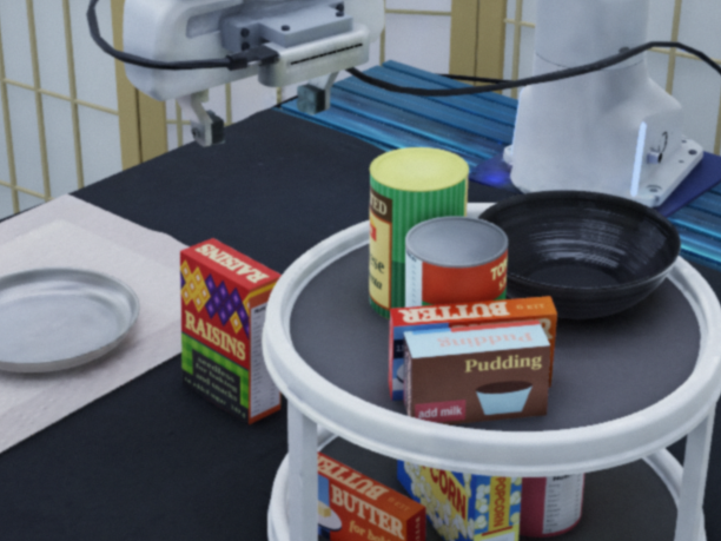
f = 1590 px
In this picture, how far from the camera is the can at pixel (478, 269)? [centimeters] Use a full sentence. The camera is separated from the can at pixel (478, 269) by 96.3 cm.
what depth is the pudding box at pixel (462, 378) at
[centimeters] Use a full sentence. The camera is separated from the pudding box at pixel (462, 378) by 93.6 cm.
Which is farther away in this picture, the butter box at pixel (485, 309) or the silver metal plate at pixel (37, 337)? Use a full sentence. From the camera's viewpoint, the farther of the butter box at pixel (485, 309) and the silver metal plate at pixel (37, 337) is the silver metal plate.
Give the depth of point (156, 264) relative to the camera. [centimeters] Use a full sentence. The range from the camera to point (156, 264) is 148.3 cm.
